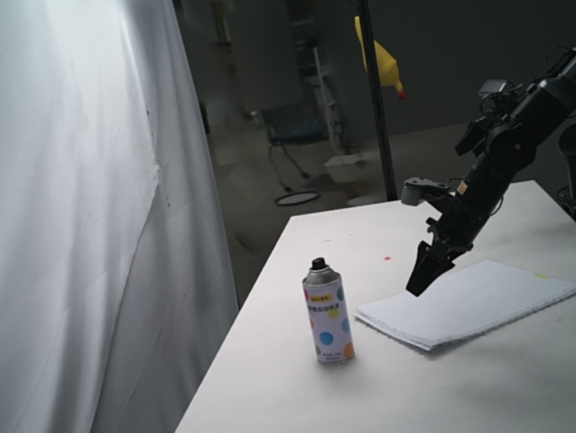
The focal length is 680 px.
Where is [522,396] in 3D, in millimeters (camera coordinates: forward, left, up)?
(858, -294, -226)

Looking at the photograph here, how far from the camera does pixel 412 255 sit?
1.432 m

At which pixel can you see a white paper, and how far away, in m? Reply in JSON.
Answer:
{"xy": [408, 315], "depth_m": 1.134}

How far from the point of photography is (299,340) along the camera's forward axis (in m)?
1.138

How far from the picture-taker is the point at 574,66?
874mm

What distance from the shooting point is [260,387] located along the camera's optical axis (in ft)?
3.305

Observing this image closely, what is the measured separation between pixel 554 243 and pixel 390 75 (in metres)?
0.723

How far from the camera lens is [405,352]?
40.50 inches

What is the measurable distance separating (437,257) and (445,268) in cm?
1.8

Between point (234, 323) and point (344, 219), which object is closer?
point (234, 323)

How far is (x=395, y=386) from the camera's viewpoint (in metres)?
0.938

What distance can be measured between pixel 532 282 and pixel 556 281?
0.038 meters

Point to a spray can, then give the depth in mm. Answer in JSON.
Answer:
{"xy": [334, 332], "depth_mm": 1010}

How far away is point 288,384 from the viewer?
1.000 metres

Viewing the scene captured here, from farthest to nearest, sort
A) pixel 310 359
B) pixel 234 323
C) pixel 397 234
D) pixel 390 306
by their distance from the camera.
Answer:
pixel 397 234 → pixel 234 323 → pixel 390 306 → pixel 310 359

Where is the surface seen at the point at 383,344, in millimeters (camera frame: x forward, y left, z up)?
(1066, -150, -200)

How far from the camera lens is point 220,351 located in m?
1.153

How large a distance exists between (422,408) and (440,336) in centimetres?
17.0

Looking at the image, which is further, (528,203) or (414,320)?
(528,203)
